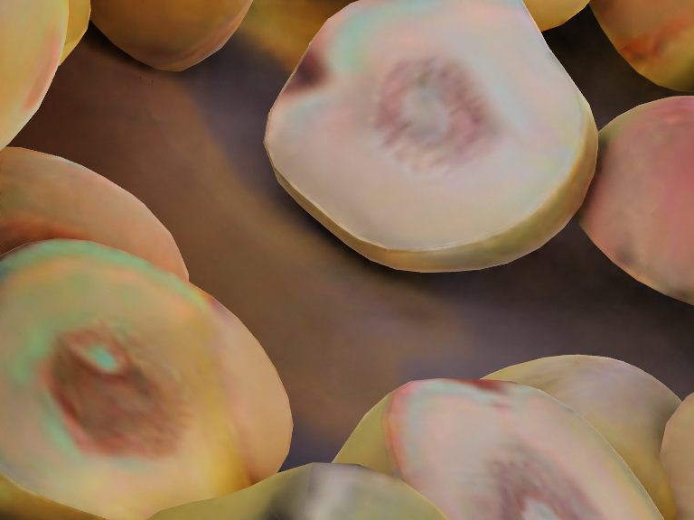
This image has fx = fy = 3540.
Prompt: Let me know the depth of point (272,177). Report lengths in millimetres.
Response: About 692mm.

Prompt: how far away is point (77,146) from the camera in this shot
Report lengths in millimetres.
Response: About 670mm.

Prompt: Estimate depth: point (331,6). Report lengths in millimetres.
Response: About 753mm.

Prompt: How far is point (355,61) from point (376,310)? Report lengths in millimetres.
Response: About 49mm.

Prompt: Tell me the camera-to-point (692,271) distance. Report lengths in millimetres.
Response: About 668mm.

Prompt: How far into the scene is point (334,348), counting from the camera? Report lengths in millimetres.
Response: About 657mm.

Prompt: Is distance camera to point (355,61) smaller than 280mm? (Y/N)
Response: N.

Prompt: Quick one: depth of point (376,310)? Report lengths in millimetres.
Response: About 673mm.

